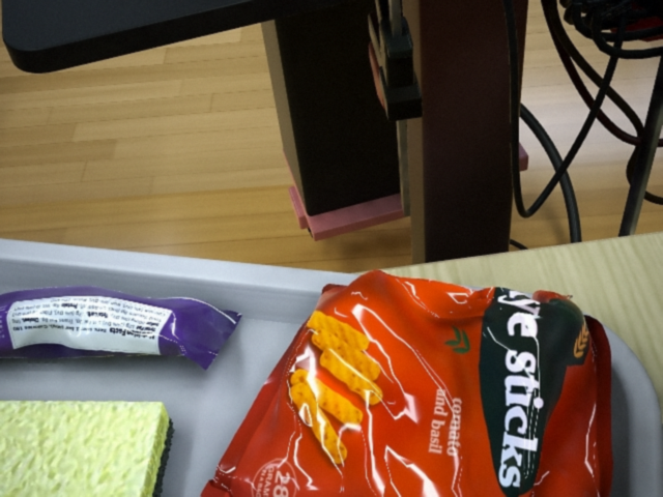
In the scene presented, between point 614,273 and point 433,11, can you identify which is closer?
point 614,273

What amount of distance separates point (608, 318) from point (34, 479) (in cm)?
24.9

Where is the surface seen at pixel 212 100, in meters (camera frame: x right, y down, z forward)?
(-0.230, -0.287, 1.731)

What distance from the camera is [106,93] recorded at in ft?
5.848

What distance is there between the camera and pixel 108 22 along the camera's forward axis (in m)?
0.472

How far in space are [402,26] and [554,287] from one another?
191 millimetres

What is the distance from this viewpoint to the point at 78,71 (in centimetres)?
184.5

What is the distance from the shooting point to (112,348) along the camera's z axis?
377 mm

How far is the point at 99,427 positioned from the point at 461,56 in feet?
1.315

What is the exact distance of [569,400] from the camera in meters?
0.298

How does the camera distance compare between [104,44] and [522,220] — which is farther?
[522,220]

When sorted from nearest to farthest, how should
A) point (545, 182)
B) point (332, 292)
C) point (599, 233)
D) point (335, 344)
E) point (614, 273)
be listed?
point (335, 344) → point (332, 292) → point (614, 273) → point (599, 233) → point (545, 182)

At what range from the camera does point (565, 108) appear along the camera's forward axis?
1613 mm

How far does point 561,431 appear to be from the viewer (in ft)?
0.975

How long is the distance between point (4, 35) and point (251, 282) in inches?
7.92

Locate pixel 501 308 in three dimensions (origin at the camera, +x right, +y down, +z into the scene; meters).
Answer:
(0.056, 0.020, 0.292)

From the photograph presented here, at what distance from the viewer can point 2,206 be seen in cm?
157.7
